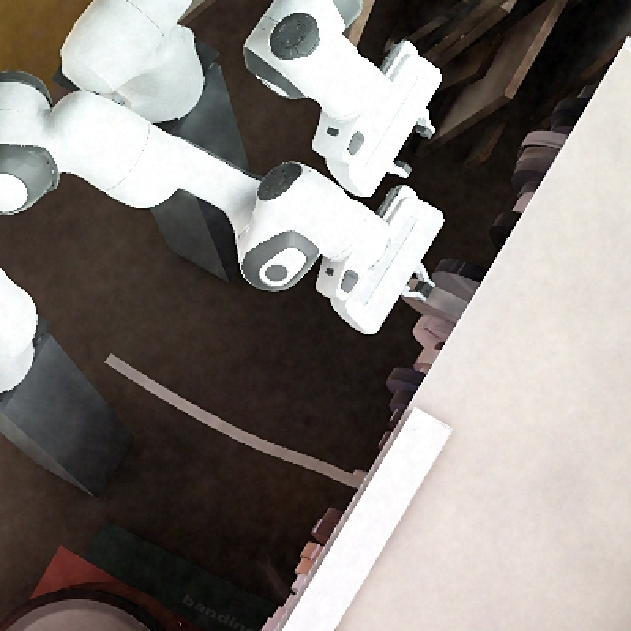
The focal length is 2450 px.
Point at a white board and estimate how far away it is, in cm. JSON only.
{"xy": [349, 563], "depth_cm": 318.6}
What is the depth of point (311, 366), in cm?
486.9
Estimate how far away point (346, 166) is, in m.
3.192
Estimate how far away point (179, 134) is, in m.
3.844
